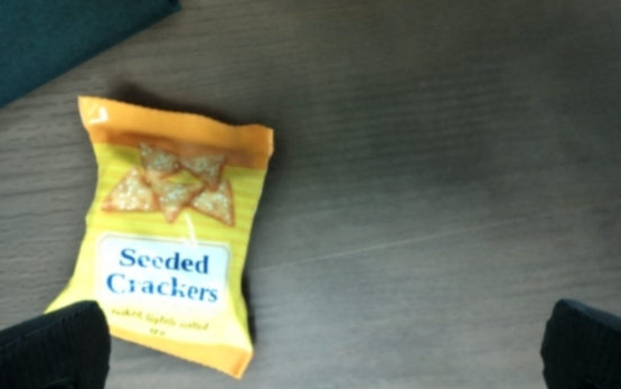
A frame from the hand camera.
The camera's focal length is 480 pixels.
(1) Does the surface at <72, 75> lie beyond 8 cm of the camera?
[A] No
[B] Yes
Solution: B
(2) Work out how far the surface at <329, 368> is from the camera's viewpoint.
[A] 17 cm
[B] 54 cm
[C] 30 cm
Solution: A
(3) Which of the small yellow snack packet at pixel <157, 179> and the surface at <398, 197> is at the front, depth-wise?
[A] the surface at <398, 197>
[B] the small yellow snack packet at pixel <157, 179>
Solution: B
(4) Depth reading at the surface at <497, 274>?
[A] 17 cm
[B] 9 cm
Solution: A
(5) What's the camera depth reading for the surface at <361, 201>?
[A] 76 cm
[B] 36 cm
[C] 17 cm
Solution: C
